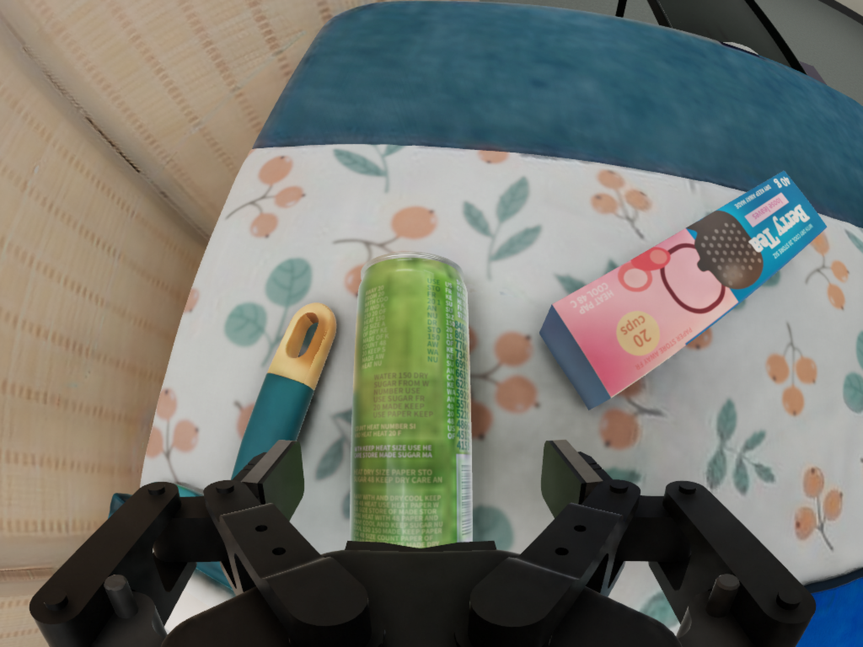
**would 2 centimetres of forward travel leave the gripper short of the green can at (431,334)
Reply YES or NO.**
YES.

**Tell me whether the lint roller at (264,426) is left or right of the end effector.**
I'm going with left.

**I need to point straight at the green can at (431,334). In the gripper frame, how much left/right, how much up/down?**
In the gripper's own frame, pointing the fingers straight at the green can at (431,334) calls for a shift of 0.4 centimetres to the right and 4.1 centimetres up.

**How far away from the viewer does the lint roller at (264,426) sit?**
20.4 centimetres or so.

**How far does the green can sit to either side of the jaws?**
0.4 centimetres to the right, roughly.

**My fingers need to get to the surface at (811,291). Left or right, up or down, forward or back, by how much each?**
The fingertips need to go 28.4 centimetres to the right, 6.7 centimetres up and 7.7 centimetres forward.

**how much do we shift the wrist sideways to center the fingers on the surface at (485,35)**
Looks like 5.9 centimetres to the right.

